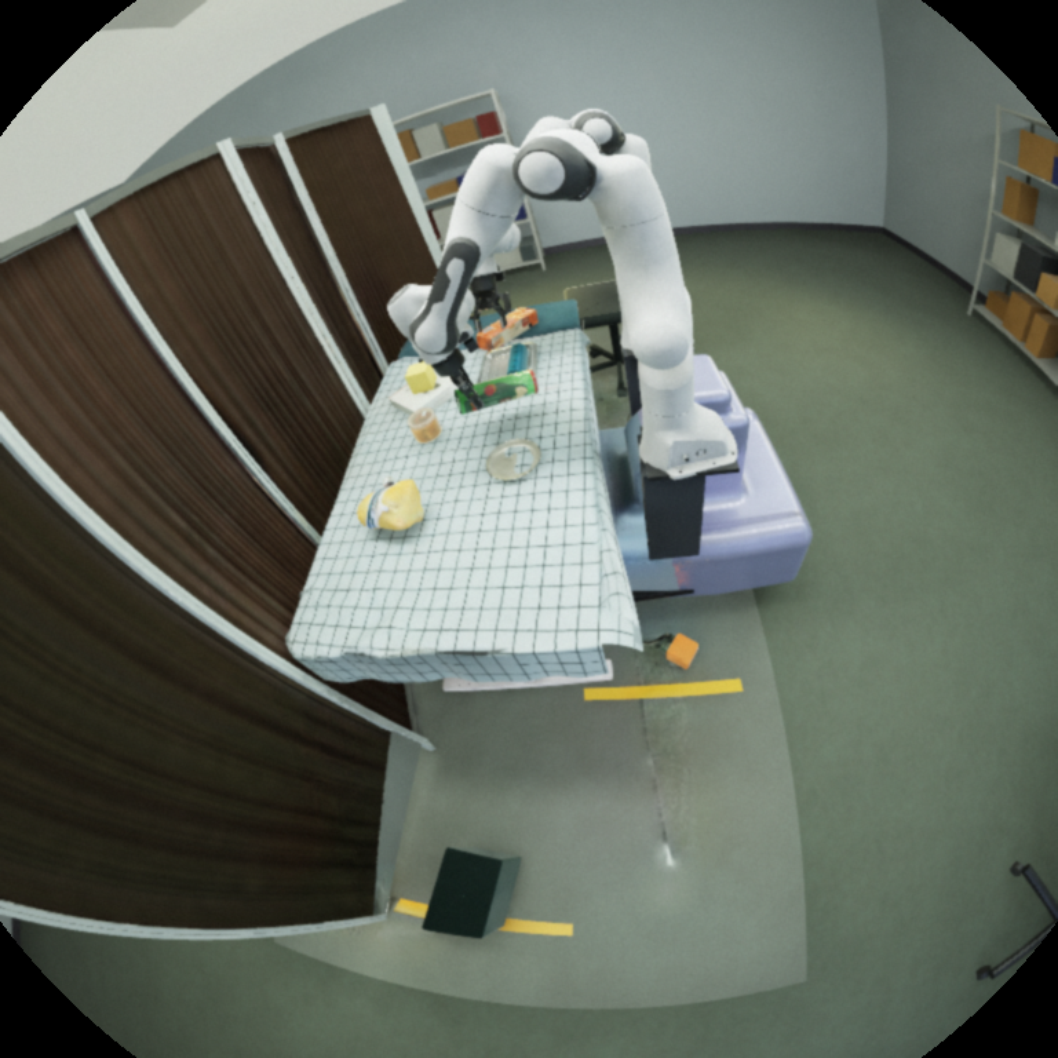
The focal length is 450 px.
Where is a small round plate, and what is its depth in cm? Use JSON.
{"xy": [498, 459], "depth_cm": 110.3}
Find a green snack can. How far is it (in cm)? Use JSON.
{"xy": [518, 383], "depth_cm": 106.9}
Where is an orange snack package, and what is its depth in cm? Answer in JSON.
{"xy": [514, 329], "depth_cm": 146.4}
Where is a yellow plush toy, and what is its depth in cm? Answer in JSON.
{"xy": [376, 514], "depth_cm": 95.5}
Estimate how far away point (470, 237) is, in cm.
64.1
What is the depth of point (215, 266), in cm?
82.7
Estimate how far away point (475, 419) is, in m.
1.24
